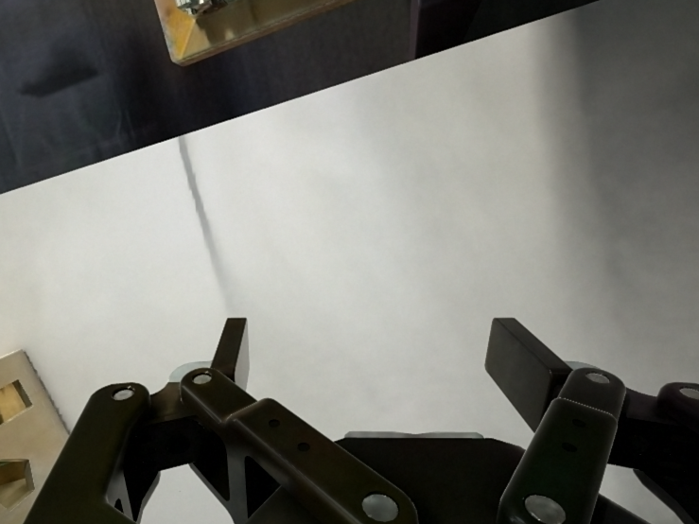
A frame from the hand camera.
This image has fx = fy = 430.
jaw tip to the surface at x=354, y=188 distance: 6.4 inches
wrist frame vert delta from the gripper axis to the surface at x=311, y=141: up 2.3 inches
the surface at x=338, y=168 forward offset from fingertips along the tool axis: 6.5 inches
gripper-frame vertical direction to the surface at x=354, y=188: up
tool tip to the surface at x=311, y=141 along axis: 6.8 inches
